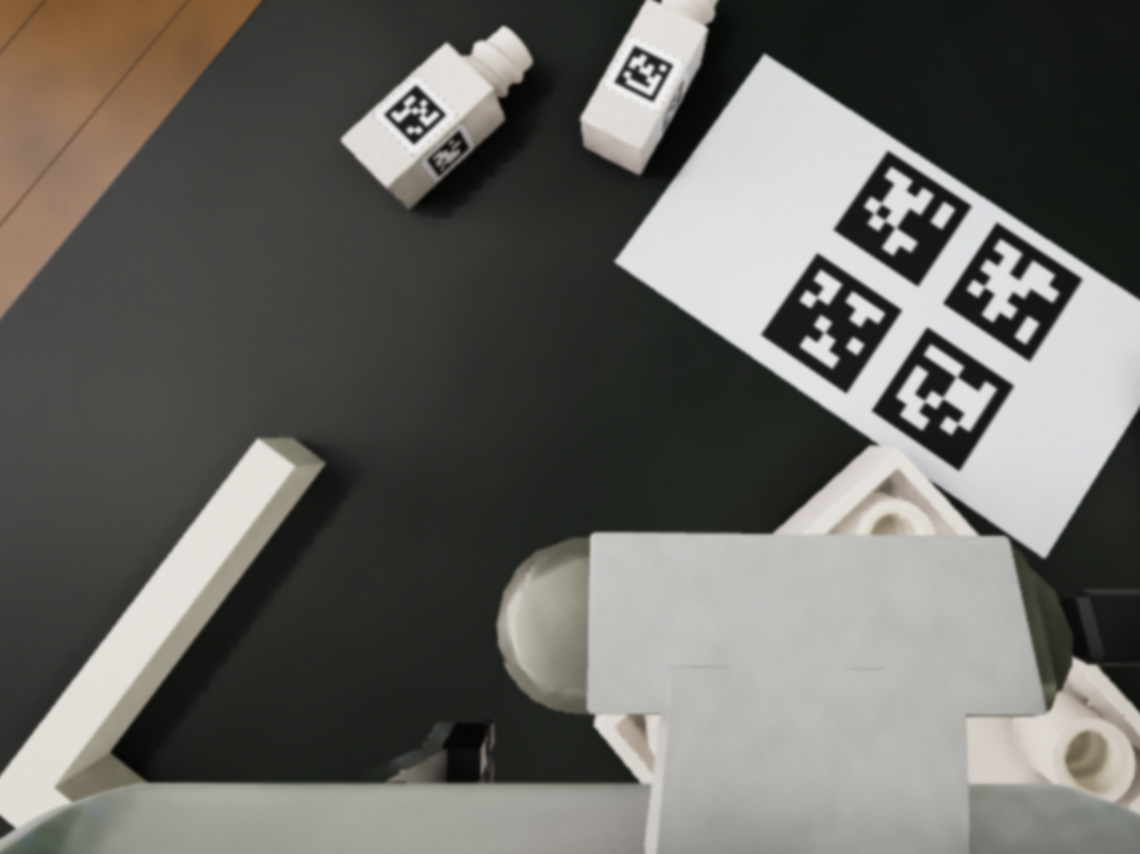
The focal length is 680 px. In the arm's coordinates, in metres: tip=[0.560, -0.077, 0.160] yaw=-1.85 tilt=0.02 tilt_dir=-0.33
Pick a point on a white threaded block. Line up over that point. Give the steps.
White threaded block: pixel (442, 136)
Spot straight below the gripper: (611, 623)
Error right in the picture ≈ -0.071 m
Error up in the picture ≈ 0.208 m
Picture right, in the arm's axes = (cos(yaw), sin(yaw)) = (cos(-1.85), sin(-1.85)) = (-0.276, -0.961)
Picture up, in the arm's axes = (-sin(yaw), cos(yaw)) = (0.961, -0.276)
Move = error right × picture right + error up × picture up = -0.071 × (-0.276, -0.961) + 0.208 × (0.961, -0.276) = (0.219, 0.011) m
Goal = tip + move = (0.560, -0.077) + (0.219, 0.011) = (0.779, -0.066) m
Length of the move = √(0.219² + 0.011²) = 0.219 m
Lined up before moving (within 0.02 m)? 0.219 ≥ 0.02, so no
